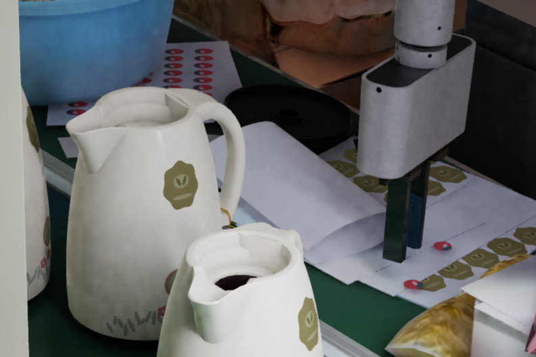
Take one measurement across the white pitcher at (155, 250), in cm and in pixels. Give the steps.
True span ≈ 23.2 cm
Edges: (155, 86), (156, 346)
Span in pixels = √((156 - 155)² + (346 - 86)²) = 260 px
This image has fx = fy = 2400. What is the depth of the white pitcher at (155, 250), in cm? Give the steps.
Depth = focal length × true span / span in pixels = 2400 × 23.2 / 260 = 214.2 cm
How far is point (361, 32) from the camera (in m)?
2.85
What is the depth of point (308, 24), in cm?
282.6
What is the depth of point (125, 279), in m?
2.12
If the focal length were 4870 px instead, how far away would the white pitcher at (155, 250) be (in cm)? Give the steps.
Depth = focal length × true span / span in pixels = 4870 × 23.2 / 260 = 434.6 cm
